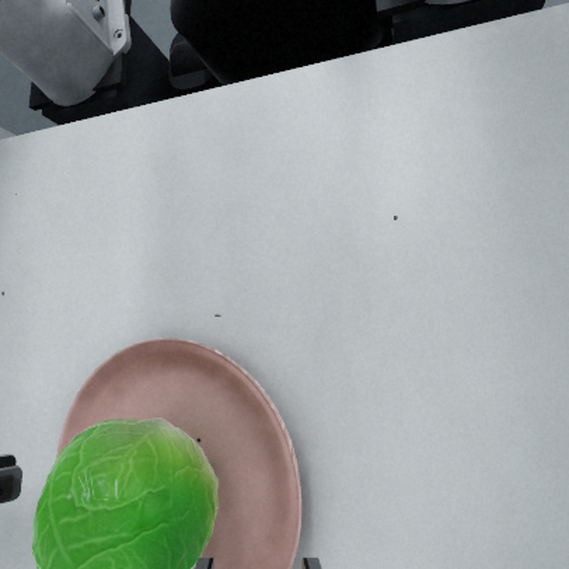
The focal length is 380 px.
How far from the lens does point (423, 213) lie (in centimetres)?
27.0

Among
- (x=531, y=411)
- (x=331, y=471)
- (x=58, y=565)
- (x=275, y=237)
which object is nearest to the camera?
(x=58, y=565)

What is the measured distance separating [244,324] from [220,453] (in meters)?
0.097

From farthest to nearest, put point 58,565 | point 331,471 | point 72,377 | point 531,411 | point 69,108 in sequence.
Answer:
point 69,108, point 72,377, point 331,471, point 531,411, point 58,565

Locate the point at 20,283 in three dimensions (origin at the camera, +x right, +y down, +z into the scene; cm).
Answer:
(-27.4, -0.2, 36.9)

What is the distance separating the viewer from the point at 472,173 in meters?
0.264

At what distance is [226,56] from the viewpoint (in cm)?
46.8

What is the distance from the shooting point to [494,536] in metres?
0.240

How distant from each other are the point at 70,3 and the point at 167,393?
47.5 cm

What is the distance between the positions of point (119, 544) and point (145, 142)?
0.311 m

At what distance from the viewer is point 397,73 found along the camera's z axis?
11.23 inches

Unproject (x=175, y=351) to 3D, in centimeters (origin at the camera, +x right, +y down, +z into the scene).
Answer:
(-8.7, 5.0, 29.1)

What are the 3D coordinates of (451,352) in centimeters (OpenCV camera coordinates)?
(10.4, 4.2, 25.6)

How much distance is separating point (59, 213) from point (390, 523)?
0.386 m

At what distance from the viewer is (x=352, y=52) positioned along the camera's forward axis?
0.475 metres

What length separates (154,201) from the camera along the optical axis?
1.094 feet

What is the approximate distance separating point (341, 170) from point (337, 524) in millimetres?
247

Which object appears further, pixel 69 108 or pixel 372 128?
pixel 69 108

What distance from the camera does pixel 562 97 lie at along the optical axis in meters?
0.254

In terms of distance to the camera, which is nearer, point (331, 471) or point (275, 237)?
point (331, 471)

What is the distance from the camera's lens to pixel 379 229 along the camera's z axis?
277mm

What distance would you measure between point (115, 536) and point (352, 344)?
0.580ft

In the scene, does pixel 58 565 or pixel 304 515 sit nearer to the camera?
pixel 58 565
